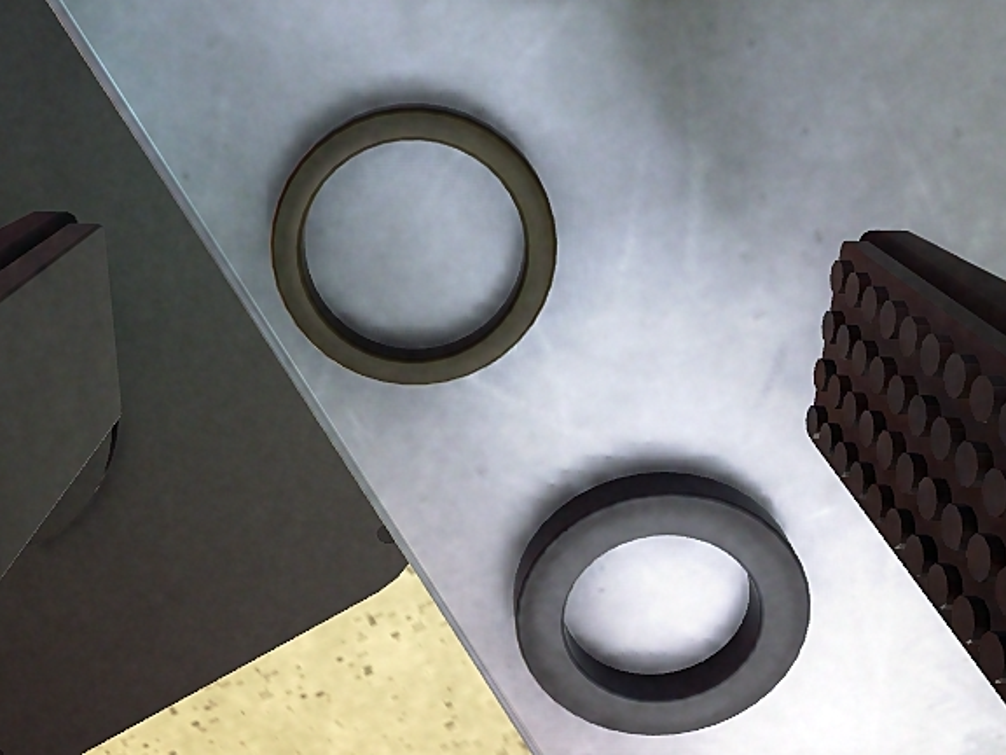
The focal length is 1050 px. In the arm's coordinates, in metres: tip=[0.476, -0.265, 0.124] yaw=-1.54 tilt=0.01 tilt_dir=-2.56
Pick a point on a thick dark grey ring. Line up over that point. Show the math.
Thick dark grey ring: pixel (650, 507)
Where the gripper would land: (457, 239)
Offset right in the picture ≈ 0.027 m
Offset up in the picture ≈ -0.035 m
Picture right, in the arm's axes = (cos(yaw), sin(yaw)) = (cos(-1.54), sin(-1.54)) = (0.031, -1.000)
Picture up, in the arm's axes = (-sin(yaw), cos(yaw)) = (1.000, 0.031)
Move = offset right × picture right + offset up × picture up = 0.027 × (0.031, -1.000) + (-0.035) × (1.000, 0.031) = (-0.034, -0.028) m
Goal = tip + move = (0.476, -0.265) + (-0.034, -0.028) = (0.442, -0.293) m
Length of the move = √((-0.034)² + (-0.028)²) = 0.044 m
Lined up before the move (within 0.02 m)? 0.044 ≥ 0.02, so no
